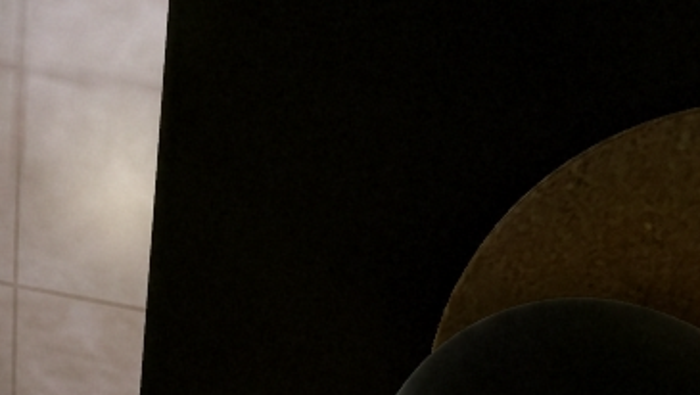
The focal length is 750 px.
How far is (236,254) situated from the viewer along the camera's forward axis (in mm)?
238

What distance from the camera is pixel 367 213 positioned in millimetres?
228

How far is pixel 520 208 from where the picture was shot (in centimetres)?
21.0

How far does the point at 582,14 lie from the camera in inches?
8.27

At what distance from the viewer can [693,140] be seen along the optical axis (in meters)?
0.200

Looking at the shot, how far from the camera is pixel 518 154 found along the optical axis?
0.715 ft

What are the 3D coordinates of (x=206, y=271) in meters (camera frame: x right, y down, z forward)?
(-0.047, 0.024, 0.240)

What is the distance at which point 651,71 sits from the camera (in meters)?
0.209

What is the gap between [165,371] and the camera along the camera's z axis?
0.248m

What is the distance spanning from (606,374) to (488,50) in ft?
0.372

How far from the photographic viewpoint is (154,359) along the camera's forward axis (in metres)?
0.248

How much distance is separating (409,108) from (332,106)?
0.90 inches

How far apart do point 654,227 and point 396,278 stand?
0.076 metres

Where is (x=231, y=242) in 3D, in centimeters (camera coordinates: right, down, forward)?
(-3.8, 1.5, 23.7)

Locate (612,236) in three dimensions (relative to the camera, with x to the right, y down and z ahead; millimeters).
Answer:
(73, 11, 207)

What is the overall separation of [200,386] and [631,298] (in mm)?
139
